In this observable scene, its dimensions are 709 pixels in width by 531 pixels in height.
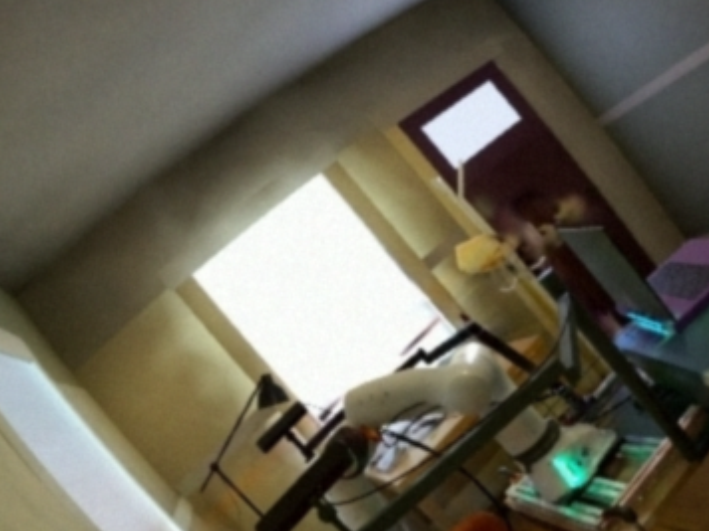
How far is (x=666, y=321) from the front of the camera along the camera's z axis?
127.2 centimetres

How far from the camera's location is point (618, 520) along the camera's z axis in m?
1.12

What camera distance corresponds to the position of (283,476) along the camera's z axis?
331.3 centimetres

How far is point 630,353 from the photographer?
1368mm

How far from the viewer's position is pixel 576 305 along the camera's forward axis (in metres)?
1.13

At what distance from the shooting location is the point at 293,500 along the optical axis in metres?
0.84

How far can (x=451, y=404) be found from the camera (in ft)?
4.25
